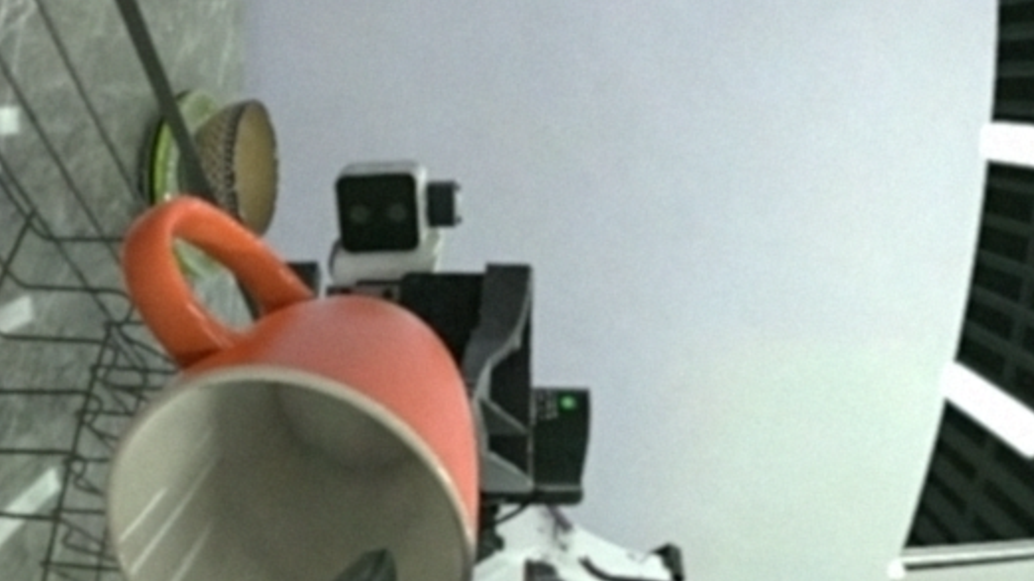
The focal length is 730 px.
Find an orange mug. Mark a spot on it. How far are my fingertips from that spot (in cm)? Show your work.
Where the fingertips would meet: at (452, 542), depth ≈ 13.5 cm
Orange mug: at (208, 554), depth ≈ 17.9 cm
Forward = object depth − fingertip depth = 17.9 − 13.5 = 4.4 cm
Right of the fingertips ≈ -6.8 cm
Down from the fingertips ≈ 1.4 cm
Distance = √(forward² + right² + down²) = √(4.4² + (-6.8)² + 1.4²) = 8.2 cm
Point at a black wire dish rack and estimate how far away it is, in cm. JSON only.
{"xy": [143, 48], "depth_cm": 26.2}
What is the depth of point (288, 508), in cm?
21.7
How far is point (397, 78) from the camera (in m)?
0.716
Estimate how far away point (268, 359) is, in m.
0.133
